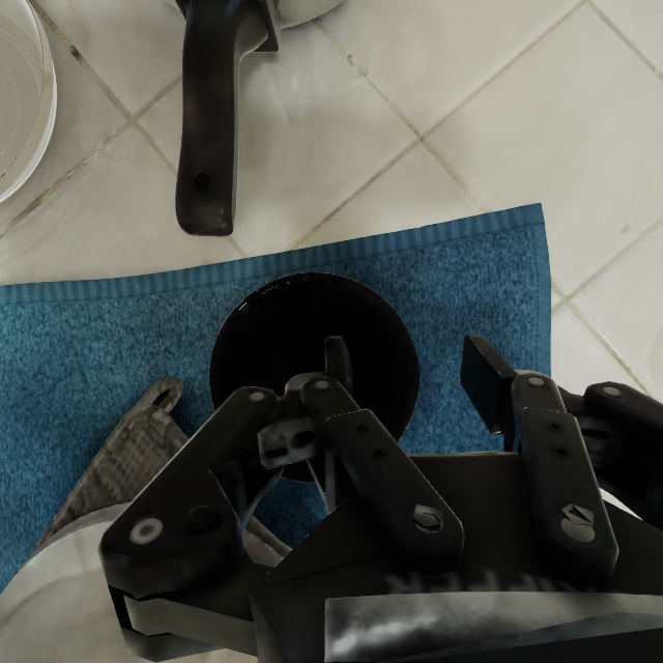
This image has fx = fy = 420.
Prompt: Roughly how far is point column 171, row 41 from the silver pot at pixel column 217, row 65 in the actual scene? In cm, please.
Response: 9.5

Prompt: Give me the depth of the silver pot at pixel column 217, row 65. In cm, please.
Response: 16.4

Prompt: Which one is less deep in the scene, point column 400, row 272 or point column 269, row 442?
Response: point column 269, row 442

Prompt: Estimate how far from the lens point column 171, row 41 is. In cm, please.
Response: 22.9

